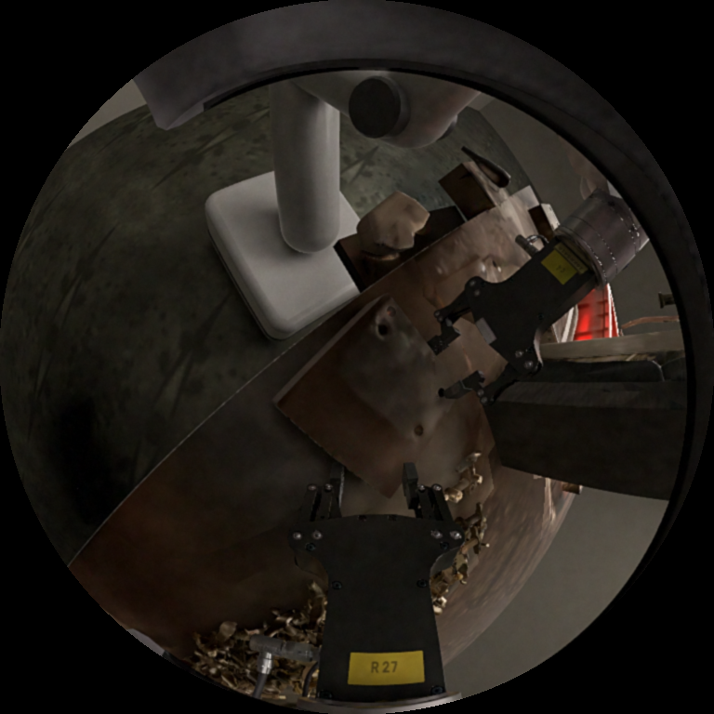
Operator: delta depth the point at 368,191 vs the metal plate near 396,395? I need it in cm. Reply in plain English.
Robot: 97.8 cm behind.
Operator: Determine the distance from the black lever handle near 491,168 to the metal plate near 396,395. I need it in cm. Reply in plain English.
Robot: I'd say 39.9 cm.
Operator: distance camera the black lever handle near 491,168
I need it in cm. Reply in plain English.
Robot: Depth: 27.8 cm.
Operator: Determine whether the point at 455,534 is located at a distance greater than 6 cm from the camera. Yes or no?
Robot: Yes
Operator: Which has the larger distance to the camera, the point at 487,322 or the point at 343,602? Reply in plain English.
Robot: The point at 487,322, I'd say.
